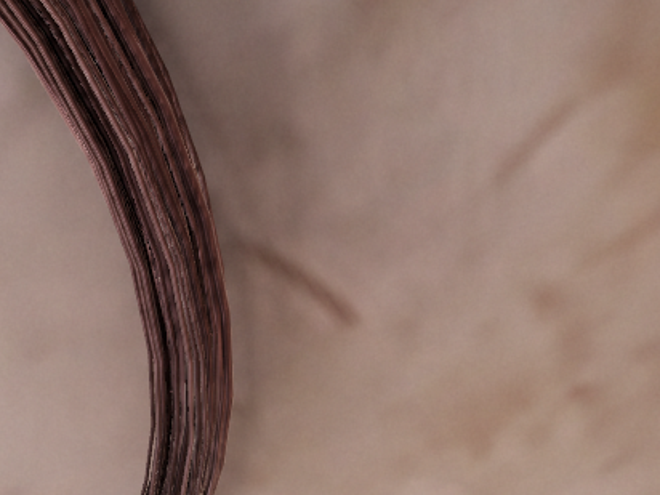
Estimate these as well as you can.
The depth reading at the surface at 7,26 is 5.1 inches.
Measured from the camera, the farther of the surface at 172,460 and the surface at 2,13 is the surface at 172,460.
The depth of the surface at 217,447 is 7.1 inches.
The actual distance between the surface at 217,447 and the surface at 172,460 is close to 0.6 inches.
